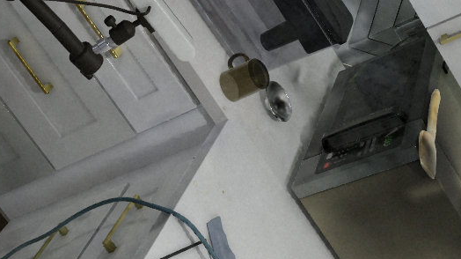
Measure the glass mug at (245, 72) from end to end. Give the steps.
True span: about 10.8 cm
Opposite edges: (220, 85), (264, 64)
Span in pixels = sqrt((264 - 220)^2 + (85 - 64)^2) = 49 px
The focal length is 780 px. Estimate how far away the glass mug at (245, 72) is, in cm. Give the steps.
Depth = focal length * true span / span in pixels = 780 * 10.8 / 49 = 171.9 cm
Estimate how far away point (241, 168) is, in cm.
165.7
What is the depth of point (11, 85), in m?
1.878
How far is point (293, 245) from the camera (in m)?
1.704
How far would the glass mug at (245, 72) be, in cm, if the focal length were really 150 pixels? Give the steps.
Depth = focal length * true span / span in pixels = 150 * 10.8 / 49 = 33.1 cm
